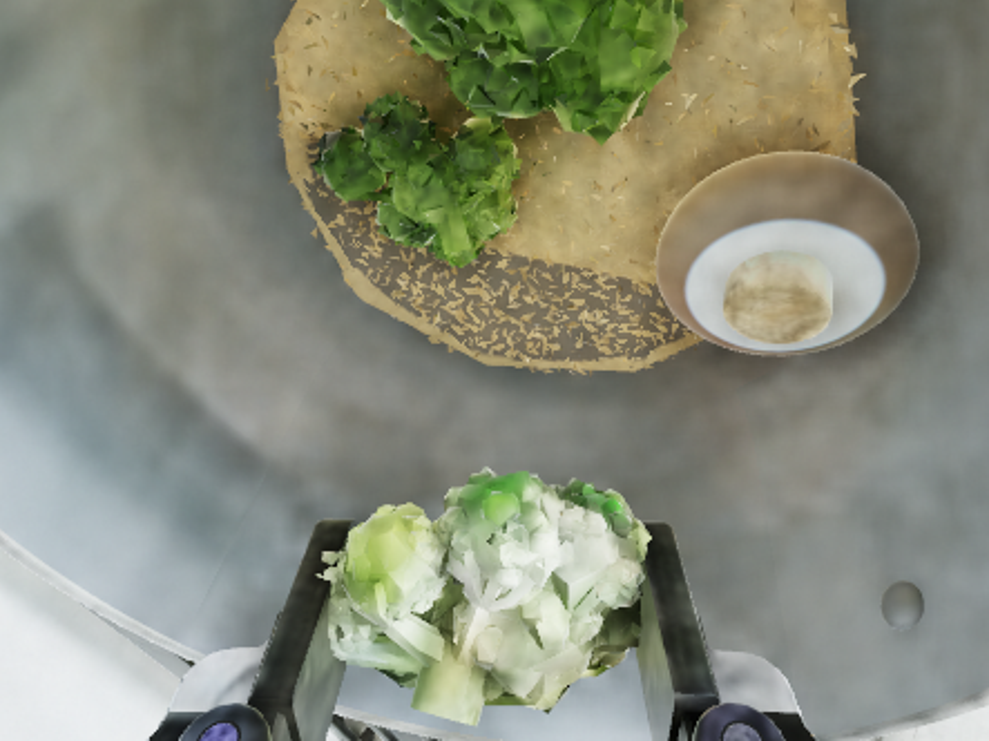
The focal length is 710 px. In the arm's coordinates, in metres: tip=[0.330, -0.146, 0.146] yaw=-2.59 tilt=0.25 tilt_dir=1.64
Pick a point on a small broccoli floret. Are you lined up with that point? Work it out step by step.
Small broccoli floret: pixel (481, 166)
Where the gripper would land: (542, 266)
Error right in the image ≈ -0.013 m
Error up in the image ≈ 0.043 m
Image right, in the arm's axes = (cos(yaw), sin(yaw)) = (cos(-2.59), sin(-2.59)) = (-0.852, -0.524)
Image up, in the arm's axes = (-sin(yaw), cos(yaw)) = (0.524, -0.852)
Move = error right · image right + error up · image up = -0.013 · (-0.852, -0.524) + 0.043 · (0.524, -0.852) = (0.034, -0.030) m
Target = tip + move = (0.330, -0.146) + (0.034, -0.030) = (0.364, -0.176) m
Length of the move = √(0.034² + (-0.030)²) = 0.045 m
Lined up (within 0.02 m)? 0.045 ≥ 0.02, so no
